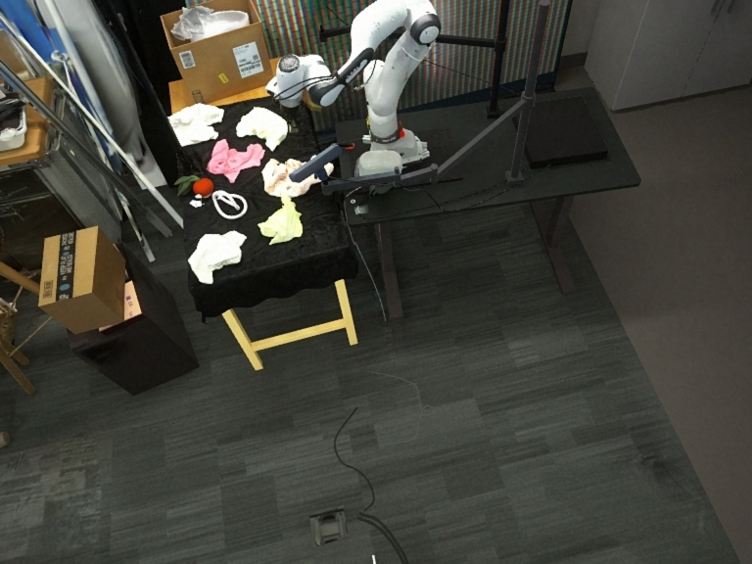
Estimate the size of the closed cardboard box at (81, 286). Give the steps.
Actual size ≈ 42.9 cm
Opposite edges: (81, 229), (81, 332)
Apparent size = 332 - 229 = 103 px
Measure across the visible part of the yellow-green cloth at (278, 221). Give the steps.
Actual size ≈ 15.4 cm
Opposite edges: (262, 233), (295, 210)
Apparent size = sqrt((295 - 262)^2 + (233 - 210)^2) = 40 px
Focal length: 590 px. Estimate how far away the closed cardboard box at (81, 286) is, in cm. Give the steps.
Depth = focal length * actual size / apparent size = 590 * 42.9 / 103 = 245.7 cm
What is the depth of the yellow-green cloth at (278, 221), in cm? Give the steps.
Depth = focal length * actual size / apparent size = 590 * 15.4 / 40 = 227.2 cm
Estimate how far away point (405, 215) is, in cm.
236.4
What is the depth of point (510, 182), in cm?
239.1
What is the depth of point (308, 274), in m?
2.270
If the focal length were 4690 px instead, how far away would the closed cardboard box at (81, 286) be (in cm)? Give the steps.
Depth = focal length * actual size / apparent size = 4690 * 42.9 / 103 = 1953.4 cm
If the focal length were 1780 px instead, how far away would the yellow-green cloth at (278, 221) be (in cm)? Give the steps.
Depth = focal length * actual size / apparent size = 1780 * 15.4 / 40 = 685.3 cm
